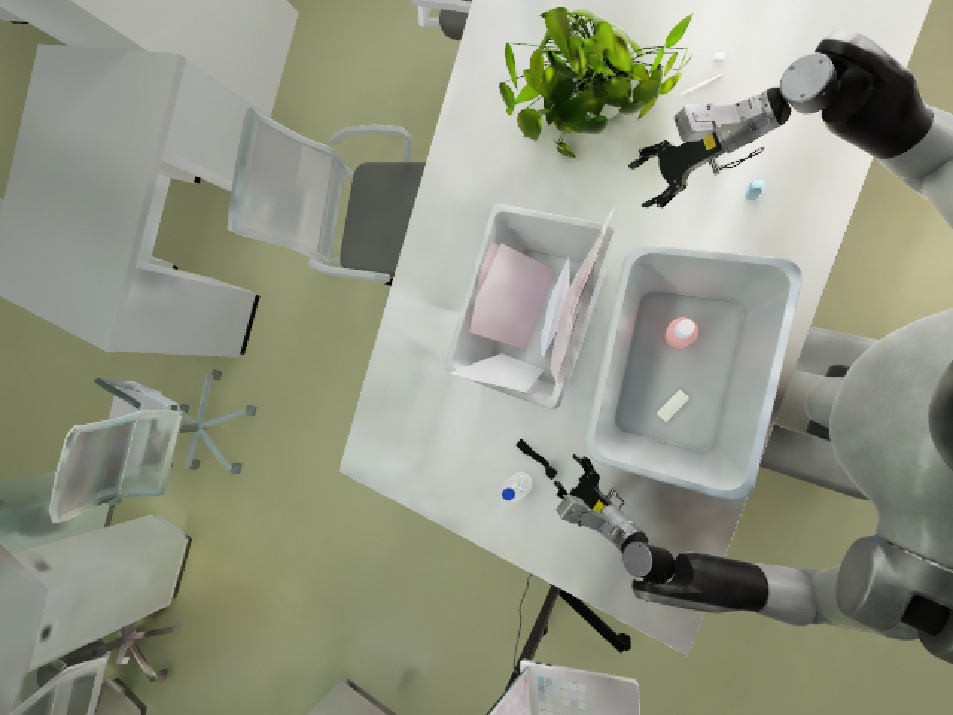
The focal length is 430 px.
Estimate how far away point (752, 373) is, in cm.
83.7
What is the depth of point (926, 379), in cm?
49.0
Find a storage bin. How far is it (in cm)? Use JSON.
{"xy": [648, 291], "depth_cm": 105.9}
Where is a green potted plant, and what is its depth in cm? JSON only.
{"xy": [594, 93], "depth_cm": 95.3}
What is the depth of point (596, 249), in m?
0.867
